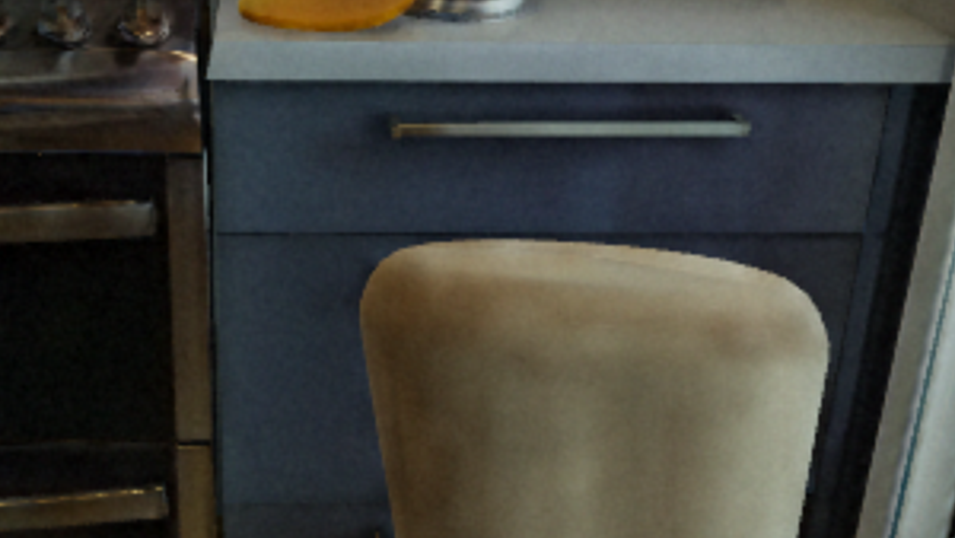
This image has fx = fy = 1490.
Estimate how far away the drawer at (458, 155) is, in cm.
144.0
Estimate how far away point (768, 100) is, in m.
1.416
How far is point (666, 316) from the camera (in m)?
0.119
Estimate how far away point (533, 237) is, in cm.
146.7
